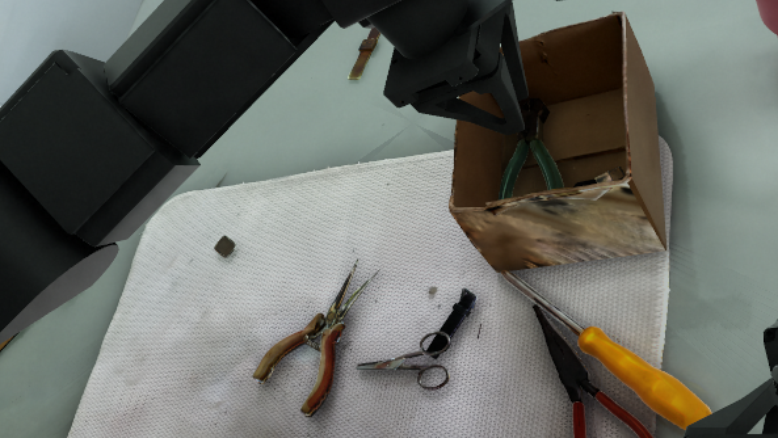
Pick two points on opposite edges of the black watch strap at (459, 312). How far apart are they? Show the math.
True size ≈ 3.8 cm
Edge pixels: (448, 334), (471, 292)
Size in pixels = √((471 - 448)² + (334 - 292)²) = 48 px
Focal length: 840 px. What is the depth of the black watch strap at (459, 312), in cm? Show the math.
Distance from the camera = focal length · true size / size in pixels = 840 · 3.8 / 48 = 66.5 cm
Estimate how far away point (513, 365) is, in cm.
63.6
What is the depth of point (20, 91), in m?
0.529
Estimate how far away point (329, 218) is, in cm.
82.7
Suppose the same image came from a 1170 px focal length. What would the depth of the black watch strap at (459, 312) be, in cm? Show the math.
Distance from the camera = focal length · true size / size in pixels = 1170 · 3.8 / 48 = 92.6 cm
